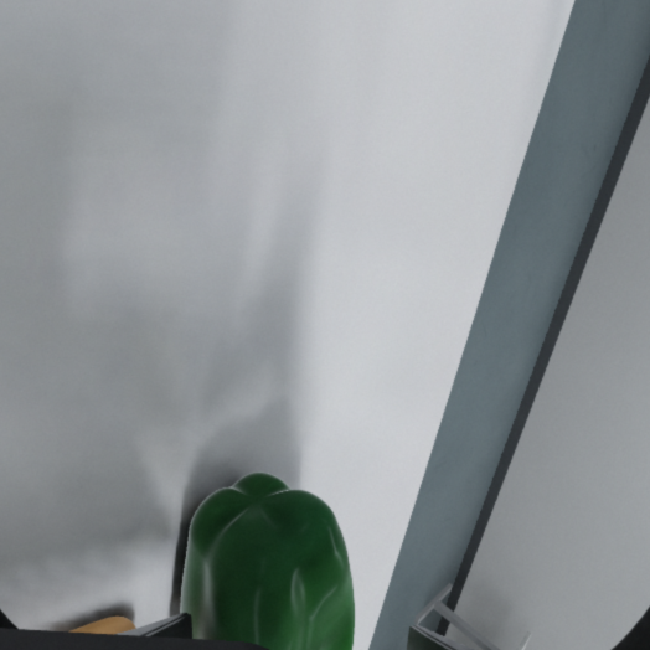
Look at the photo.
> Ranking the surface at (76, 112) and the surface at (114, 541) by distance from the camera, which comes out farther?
surface at (114, 541)
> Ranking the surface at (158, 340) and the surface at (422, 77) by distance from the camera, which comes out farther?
surface at (422, 77)
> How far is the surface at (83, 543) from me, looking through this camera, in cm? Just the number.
12.8
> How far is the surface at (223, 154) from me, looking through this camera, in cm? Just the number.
12.8
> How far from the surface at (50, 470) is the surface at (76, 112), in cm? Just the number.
9.8
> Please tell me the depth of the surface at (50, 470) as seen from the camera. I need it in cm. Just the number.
11.3
